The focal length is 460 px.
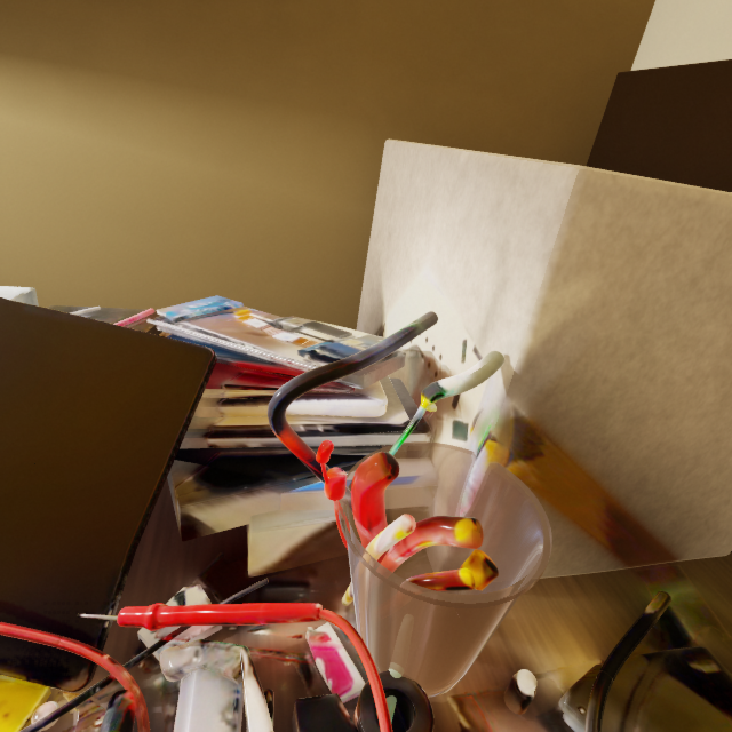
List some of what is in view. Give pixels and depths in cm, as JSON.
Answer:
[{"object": "off-white curved tube", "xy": [472, 378], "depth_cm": 20.8}, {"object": "red probe", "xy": [261, 611], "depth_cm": 19.0}, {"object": "glue tube", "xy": [207, 695], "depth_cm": 19.2}, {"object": "dark curved rod", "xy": [399, 339], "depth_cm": 16.8}]

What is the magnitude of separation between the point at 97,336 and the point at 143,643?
0.541ft

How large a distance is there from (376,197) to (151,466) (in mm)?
350

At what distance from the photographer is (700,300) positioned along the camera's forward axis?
0.221 metres

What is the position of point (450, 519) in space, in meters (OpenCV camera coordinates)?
(0.033, 0.060, 0.178)

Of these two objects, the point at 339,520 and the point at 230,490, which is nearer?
the point at 339,520

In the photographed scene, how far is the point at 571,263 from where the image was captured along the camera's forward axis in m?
0.196

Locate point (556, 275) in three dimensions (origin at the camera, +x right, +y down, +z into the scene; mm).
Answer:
(82, -39, 197)

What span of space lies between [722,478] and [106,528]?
1.198 feet

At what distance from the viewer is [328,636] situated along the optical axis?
240 millimetres

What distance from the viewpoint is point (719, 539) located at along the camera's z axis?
0.331 m

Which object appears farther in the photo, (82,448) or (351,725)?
(82,448)

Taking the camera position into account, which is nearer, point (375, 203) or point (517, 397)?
point (517, 397)

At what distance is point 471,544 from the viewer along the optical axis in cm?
17.1

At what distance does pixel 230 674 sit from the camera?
0.197m

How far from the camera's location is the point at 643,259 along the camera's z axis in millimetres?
203

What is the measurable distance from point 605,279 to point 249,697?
23.6cm

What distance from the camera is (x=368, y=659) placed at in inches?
6.45
